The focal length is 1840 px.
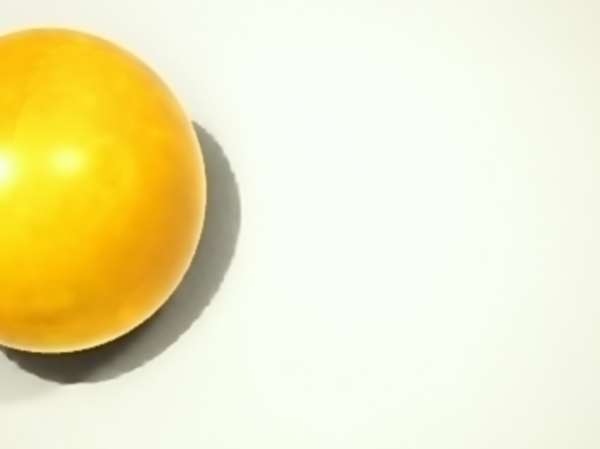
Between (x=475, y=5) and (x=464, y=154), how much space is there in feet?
0.116

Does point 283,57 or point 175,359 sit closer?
point 175,359

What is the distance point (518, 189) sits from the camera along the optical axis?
342 millimetres

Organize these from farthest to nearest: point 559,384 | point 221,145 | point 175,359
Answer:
point 221,145
point 175,359
point 559,384

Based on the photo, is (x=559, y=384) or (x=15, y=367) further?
(x=15, y=367)

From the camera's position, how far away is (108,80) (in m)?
0.327

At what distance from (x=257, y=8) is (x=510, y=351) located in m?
0.102

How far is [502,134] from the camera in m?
0.350

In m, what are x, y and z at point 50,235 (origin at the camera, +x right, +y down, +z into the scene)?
(-0.043, 0.002, 0.316)

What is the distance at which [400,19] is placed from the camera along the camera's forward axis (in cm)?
37.2

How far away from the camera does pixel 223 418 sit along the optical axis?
337mm

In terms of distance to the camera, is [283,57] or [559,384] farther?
[283,57]

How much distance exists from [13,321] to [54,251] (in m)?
0.016

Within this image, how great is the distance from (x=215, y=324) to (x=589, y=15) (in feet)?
0.307

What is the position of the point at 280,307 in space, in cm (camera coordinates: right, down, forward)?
(-0.4, 1.5, 34.6)

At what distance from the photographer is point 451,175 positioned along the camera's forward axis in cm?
34.9

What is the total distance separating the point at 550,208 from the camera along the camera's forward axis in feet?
1.109

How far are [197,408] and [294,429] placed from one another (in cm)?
2.0

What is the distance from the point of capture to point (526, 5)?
36.4cm

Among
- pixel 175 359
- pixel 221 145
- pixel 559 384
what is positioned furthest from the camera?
pixel 221 145

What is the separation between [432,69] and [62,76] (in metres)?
0.079

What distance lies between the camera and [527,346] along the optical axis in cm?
32.5

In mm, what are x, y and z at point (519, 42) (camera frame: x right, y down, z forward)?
(43, -35, 360)
